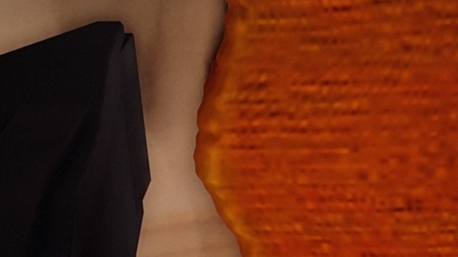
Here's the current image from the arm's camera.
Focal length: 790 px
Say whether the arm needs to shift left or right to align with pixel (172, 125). Left
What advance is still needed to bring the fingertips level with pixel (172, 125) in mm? 11 mm
